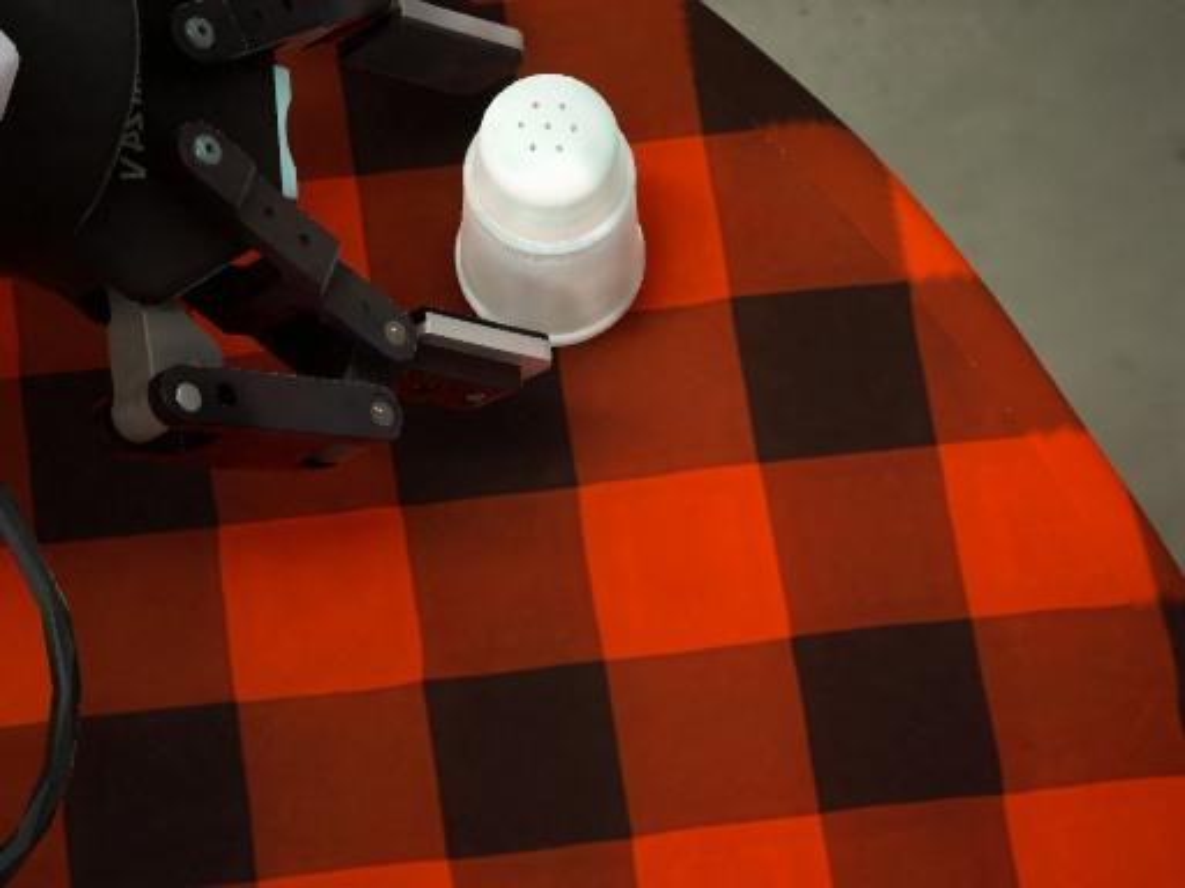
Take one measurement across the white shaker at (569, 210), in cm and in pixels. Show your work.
Real span ≈ 3.7 cm
Endpoints: (462, 210), (636, 210)
Span in the image = 636 − 462 = 174 px
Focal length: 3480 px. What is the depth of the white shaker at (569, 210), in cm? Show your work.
Distance from the camera = focal length × real span / span in the image = 3480 × 3.7 / 174 = 74.0 cm
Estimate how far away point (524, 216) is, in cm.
73.1
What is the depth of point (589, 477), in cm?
77.4
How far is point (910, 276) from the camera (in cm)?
79.0
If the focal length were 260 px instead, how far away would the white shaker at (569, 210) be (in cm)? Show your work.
Distance from the camera = focal length × real span / span in the image = 260 × 3.7 / 174 = 5.5 cm
